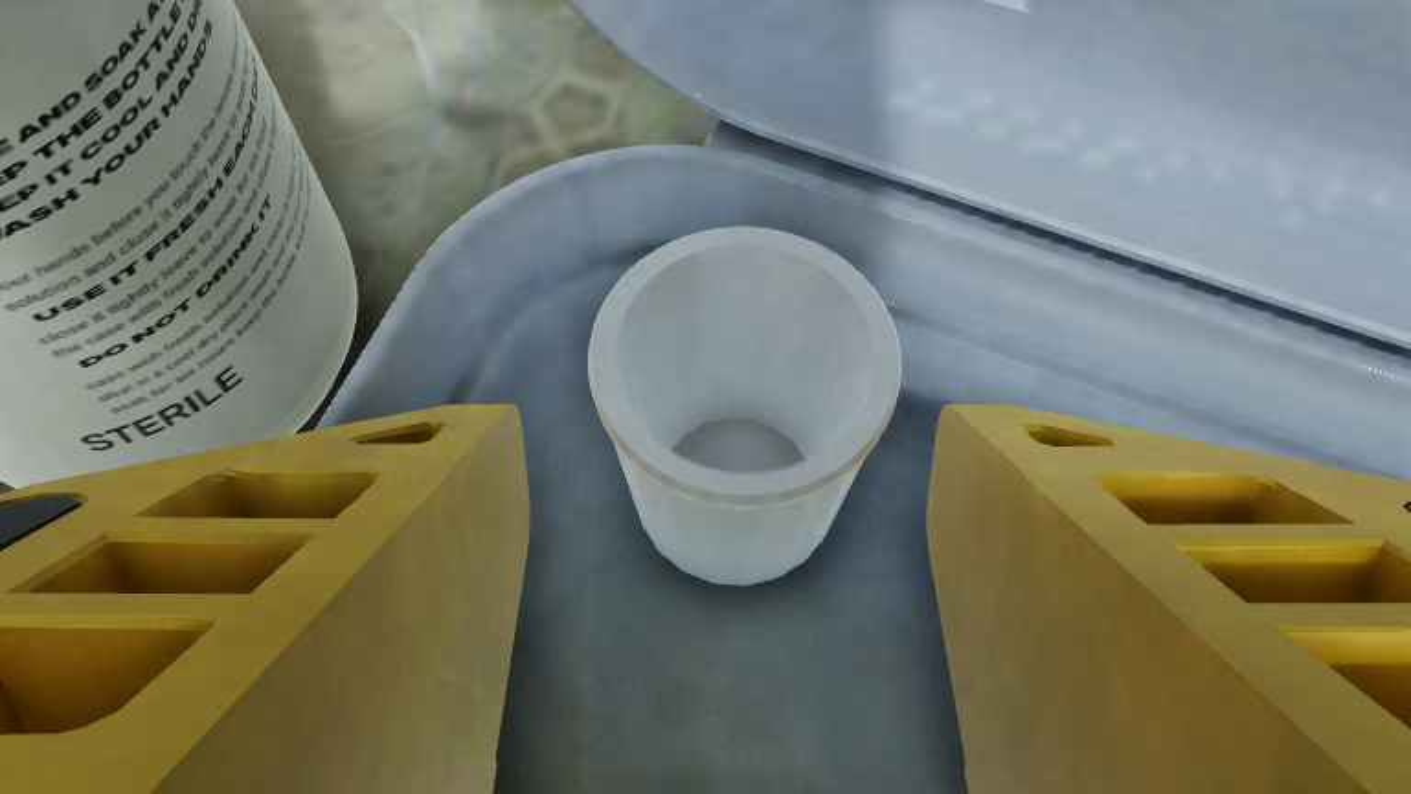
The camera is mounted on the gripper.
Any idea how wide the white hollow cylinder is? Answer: It measures about 0.024 m.
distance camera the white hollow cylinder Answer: I'd say 0.117 m.
